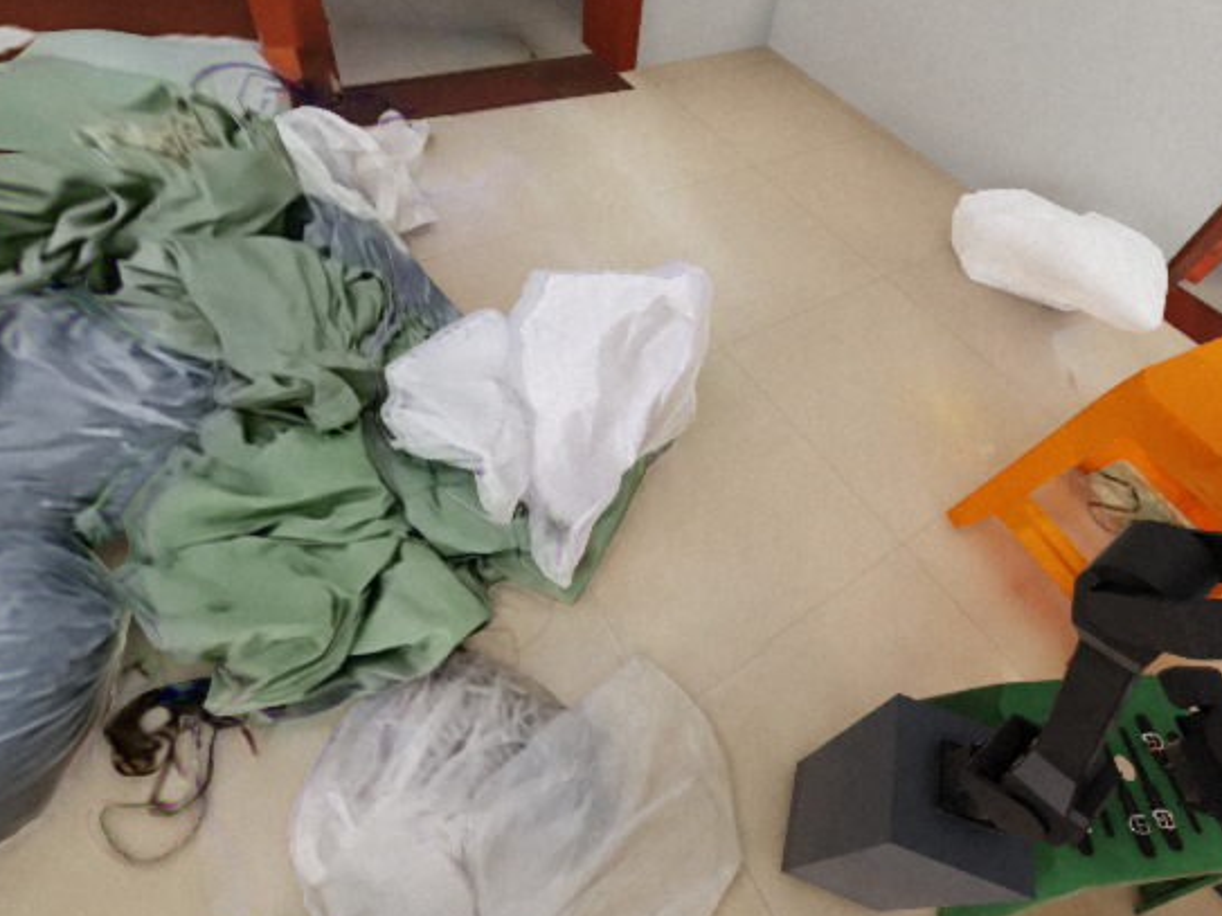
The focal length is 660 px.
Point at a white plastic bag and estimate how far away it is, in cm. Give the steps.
Location: (606, 356)
Edge pixels: (475, 478), (677, 260)
Apparent size = √((677 − 475)² + (478 − 260)²) = 297 px
Actual size ≈ 47.6 cm
Distance from the camera = focal length × actual size ÷ apparent size = 660 × 47.6 ÷ 297 = 105.8 cm
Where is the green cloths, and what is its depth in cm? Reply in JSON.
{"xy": [309, 318], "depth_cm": 119.8}
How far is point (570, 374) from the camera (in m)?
1.049
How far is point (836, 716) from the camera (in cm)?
106.1
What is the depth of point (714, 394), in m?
1.468
